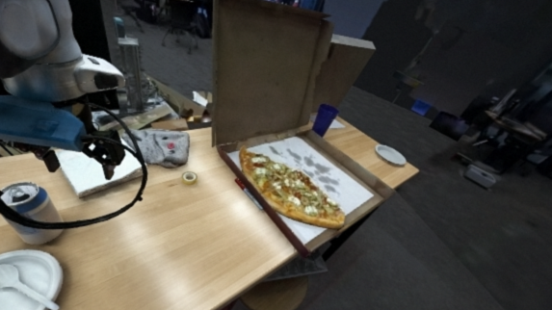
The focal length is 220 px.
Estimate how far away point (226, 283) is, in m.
0.464
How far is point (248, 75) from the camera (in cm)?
72.6
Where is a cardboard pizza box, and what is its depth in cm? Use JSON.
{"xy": [260, 107], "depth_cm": 82.7}
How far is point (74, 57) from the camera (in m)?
0.271
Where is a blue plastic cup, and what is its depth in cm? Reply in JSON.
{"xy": [324, 116], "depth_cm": 94.3}
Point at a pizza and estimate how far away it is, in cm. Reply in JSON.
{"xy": [277, 176], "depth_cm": 73.9}
